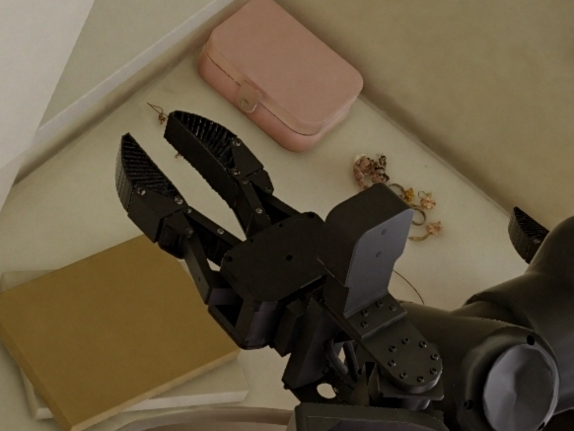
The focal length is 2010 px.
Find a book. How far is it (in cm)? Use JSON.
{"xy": [109, 322], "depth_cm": 191.7}
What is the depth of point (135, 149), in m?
1.324
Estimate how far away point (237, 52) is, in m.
2.143
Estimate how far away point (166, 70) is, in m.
2.169
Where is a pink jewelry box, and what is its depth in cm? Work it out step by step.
Pixel: (275, 63)
Edge pixels: (219, 25), (338, 124)
Span in the image = sqrt((338 - 219)^2 + (124 - 25)^2) = 155 px
Real span: about 16.7 cm
Depth = focal length * real span / span in the image = 2010 * 16.7 / 155 = 216.6 cm
